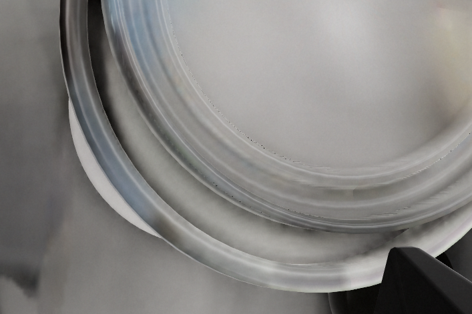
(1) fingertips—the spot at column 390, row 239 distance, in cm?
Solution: 7.3cm
